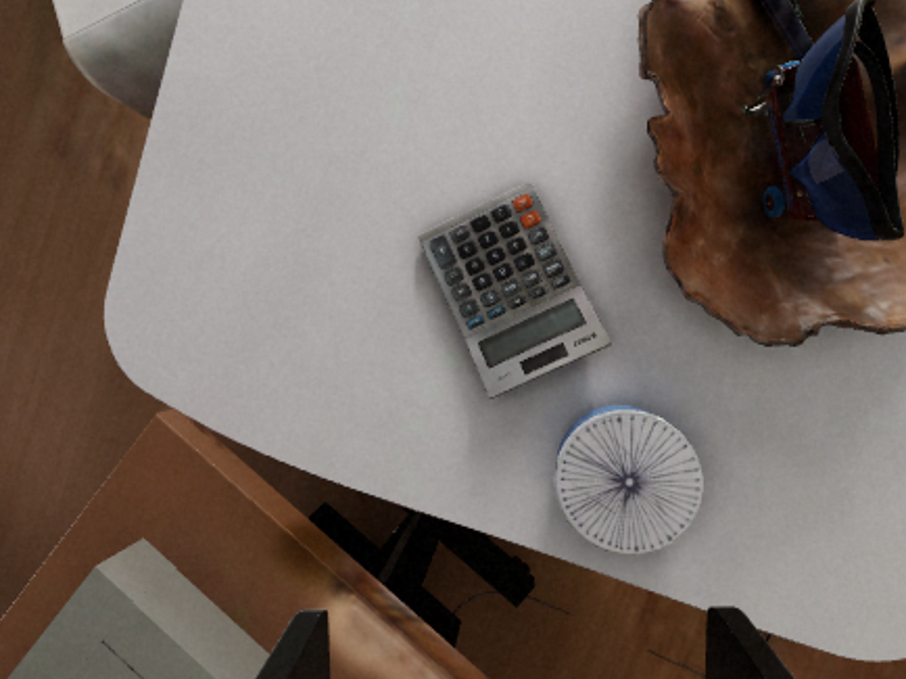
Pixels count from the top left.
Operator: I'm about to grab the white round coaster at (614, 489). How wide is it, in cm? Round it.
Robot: 10 cm.
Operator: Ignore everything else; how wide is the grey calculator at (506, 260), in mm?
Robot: 98 mm.
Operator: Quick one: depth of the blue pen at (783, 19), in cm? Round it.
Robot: 28 cm.
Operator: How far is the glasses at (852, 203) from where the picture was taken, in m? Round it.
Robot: 0.23 m.
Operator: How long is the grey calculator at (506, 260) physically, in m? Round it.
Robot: 0.14 m.
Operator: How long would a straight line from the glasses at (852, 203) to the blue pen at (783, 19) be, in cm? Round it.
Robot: 15 cm.
